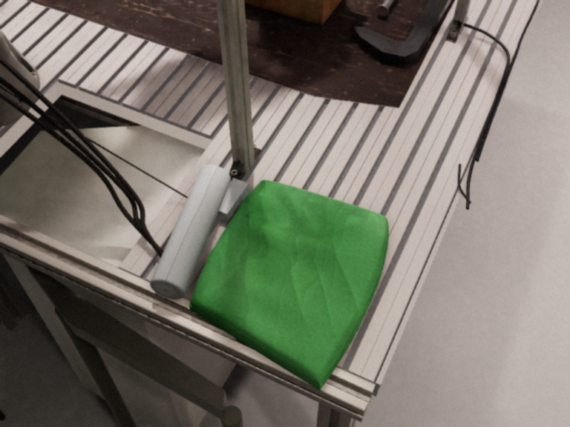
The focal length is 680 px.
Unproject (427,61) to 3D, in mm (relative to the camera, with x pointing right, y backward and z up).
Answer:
(252, -1200, 269)

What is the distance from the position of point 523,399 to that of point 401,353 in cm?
30.2

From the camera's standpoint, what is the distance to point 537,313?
1.754m

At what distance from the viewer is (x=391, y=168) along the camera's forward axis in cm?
105.3

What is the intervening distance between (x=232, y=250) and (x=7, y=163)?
1.397 meters

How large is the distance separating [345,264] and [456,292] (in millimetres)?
970

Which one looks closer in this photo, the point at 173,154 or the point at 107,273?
the point at 107,273

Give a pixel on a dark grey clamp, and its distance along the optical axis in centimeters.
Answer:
(418, 41), 119.7 centimeters

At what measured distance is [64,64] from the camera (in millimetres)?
1196

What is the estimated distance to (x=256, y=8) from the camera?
128.9 cm

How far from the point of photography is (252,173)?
1047 mm

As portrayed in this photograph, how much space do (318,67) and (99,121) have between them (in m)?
1.172

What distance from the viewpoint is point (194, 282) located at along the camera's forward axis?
93.1 centimetres

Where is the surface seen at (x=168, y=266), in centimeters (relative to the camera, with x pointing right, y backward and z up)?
(-15.2, -88.9, -6.9)

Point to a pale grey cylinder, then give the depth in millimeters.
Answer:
[197, 227], 931 millimeters

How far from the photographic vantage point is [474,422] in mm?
1586

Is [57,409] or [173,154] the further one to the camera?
[57,409]

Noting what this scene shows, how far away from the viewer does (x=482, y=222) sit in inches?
75.86

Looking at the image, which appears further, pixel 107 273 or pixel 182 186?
pixel 182 186
